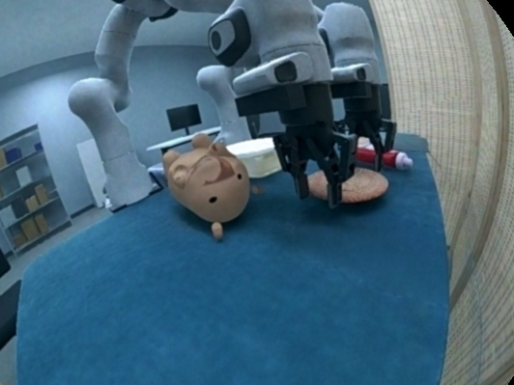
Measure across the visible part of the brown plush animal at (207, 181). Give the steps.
Physical size ≈ 12.6 cm
Edge pixels: (184, 205), (234, 154)
Size in the image = √((234 - 184)² + (205 - 154)²) = 71 px
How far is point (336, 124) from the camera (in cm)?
40.7
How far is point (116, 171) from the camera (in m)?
0.554
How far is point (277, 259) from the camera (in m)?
0.262
